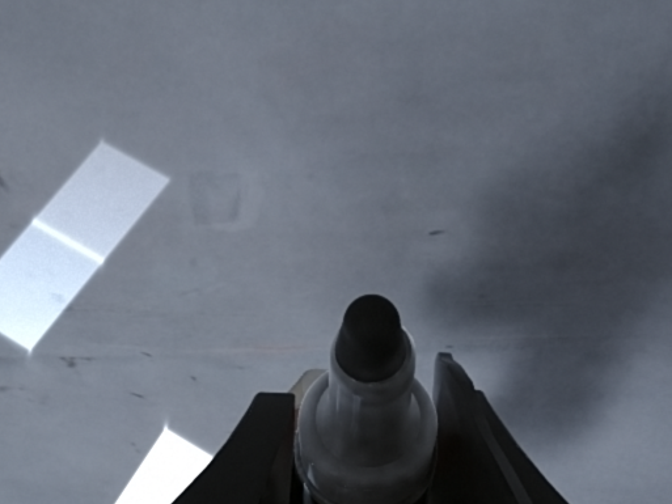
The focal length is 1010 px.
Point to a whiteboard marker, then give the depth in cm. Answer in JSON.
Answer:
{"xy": [379, 397], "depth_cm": 8.2}

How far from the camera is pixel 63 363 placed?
20.2 cm

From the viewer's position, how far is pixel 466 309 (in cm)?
17.8

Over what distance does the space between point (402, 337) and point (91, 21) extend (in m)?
0.057

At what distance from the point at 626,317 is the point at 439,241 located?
0.045m

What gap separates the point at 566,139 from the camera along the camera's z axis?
0.132 metres

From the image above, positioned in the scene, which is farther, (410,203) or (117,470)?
(117,470)

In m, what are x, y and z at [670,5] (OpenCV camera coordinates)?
(0.036, -0.026, 0.110)

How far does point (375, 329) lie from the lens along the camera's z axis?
0.076 meters

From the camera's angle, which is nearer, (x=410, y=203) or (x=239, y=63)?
(x=239, y=63)

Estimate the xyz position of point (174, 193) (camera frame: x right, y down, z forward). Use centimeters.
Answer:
(-2.3, -0.8, 14.5)

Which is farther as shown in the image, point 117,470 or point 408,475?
point 117,470

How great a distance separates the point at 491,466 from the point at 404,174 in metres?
0.060

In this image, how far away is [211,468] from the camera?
9.9 centimetres

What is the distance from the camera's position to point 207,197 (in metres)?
0.146

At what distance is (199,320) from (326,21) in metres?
0.083

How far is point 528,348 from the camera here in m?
0.193

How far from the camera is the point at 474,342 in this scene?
0.190 metres
